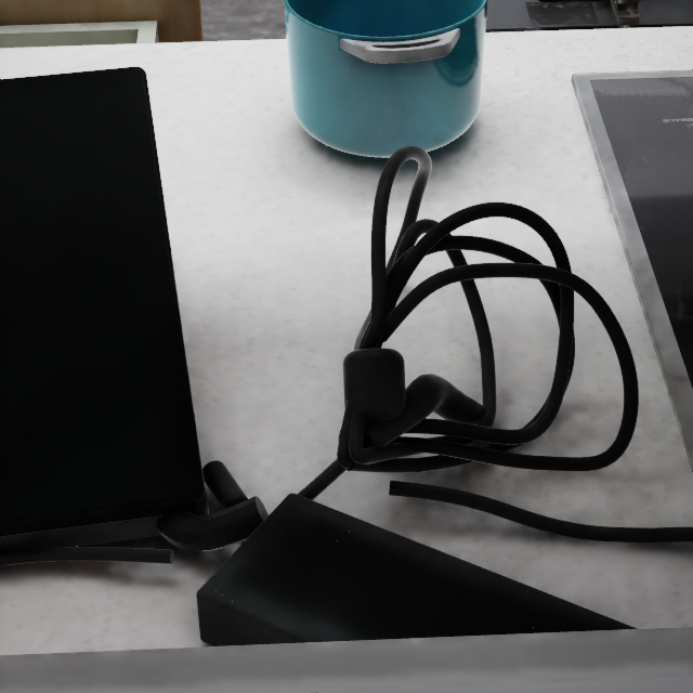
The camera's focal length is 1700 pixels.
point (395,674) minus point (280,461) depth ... -23.4cm
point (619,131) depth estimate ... 96.7cm
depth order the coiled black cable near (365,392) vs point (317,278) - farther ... Point (317,278)
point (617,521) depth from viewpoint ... 71.2cm
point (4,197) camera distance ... 76.9cm
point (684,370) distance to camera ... 78.7cm
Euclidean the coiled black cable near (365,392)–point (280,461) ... 6.5cm
